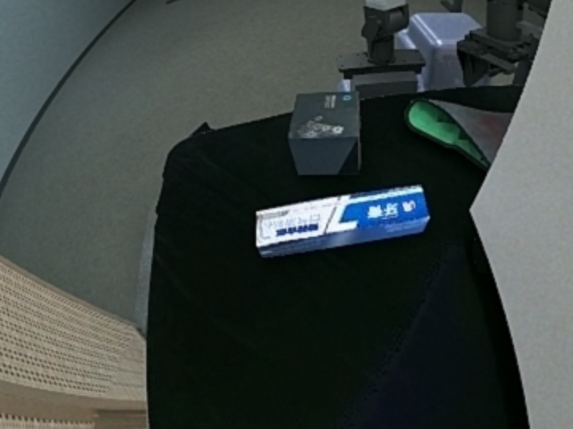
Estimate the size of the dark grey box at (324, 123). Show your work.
True size ~ 13.5 cm
Edges: (324, 92), (324, 174)
Size in pixels = 174 - 92 = 82 px
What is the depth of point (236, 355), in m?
0.373
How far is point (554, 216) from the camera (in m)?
0.191
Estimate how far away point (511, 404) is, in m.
0.285
